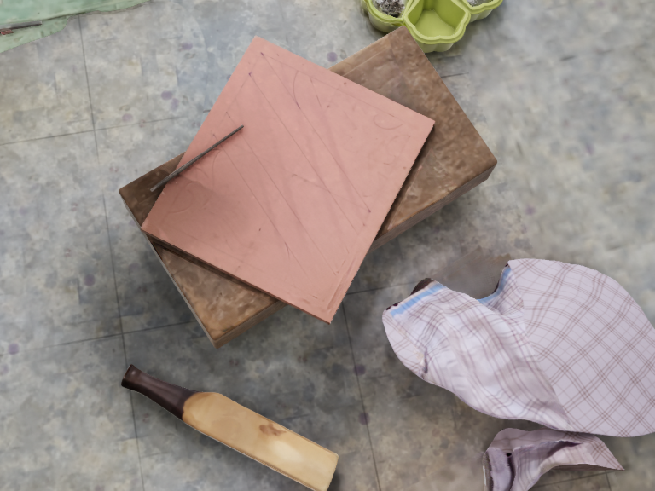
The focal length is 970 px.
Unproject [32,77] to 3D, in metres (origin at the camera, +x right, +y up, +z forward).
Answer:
(-0.443, 0.253, 1.465)

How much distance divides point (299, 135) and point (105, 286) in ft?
1.16

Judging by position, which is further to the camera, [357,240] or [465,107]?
[465,107]

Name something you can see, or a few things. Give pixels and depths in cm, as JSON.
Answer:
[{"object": "purple checked cloth", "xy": [577, 324], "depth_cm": 130.1}, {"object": "thin dark rod", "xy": [196, 158], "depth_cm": 128.1}, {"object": "pink board", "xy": [333, 186], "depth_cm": 128.5}, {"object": "wooden mallet", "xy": [310, 463], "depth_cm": 126.3}]

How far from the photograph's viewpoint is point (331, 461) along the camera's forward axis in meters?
1.27

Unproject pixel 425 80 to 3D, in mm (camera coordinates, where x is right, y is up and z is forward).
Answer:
(136, 229, 1354)

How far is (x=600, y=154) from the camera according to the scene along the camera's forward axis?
1.48 metres

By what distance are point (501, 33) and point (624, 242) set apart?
379 millimetres

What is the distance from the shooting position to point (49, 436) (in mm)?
1317

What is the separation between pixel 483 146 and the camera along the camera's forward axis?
132.8cm

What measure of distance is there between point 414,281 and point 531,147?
28.2 cm

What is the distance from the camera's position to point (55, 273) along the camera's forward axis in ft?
4.53

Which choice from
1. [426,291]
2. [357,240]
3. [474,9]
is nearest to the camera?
[357,240]

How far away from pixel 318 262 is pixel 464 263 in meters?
0.27

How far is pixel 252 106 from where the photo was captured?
4.309 ft

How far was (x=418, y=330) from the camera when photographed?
129.4cm

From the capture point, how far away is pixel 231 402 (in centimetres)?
128.1

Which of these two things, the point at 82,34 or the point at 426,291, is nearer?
the point at 426,291
